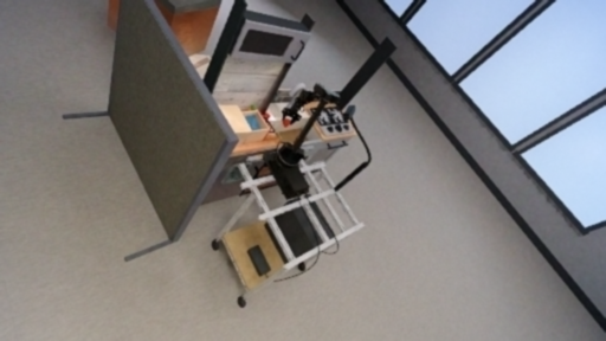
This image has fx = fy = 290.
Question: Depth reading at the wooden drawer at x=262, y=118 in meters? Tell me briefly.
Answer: The range from the camera to the wooden drawer at x=262, y=118 is 1.36 metres.

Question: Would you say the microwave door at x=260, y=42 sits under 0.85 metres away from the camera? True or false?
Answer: false

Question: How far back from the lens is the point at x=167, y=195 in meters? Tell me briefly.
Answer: The point at x=167, y=195 is at a depth of 1.34 metres.

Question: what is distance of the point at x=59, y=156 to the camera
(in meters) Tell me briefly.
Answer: Seen from the camera, the point at x=59, y=156 lies at a depth of 1.40 metres.

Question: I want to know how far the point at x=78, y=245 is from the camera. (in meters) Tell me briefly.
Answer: In camera coordinates, the point at x=78, y=245 has a depth of 1.24 metres.

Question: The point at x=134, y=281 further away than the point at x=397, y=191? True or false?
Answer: false

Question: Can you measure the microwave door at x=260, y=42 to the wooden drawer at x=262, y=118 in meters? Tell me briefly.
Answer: The distance from the microwave door at x=260, y=42 to the wooden drawer at x=262, y=118 is 0.37 metres.

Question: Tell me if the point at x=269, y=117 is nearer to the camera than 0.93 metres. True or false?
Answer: false

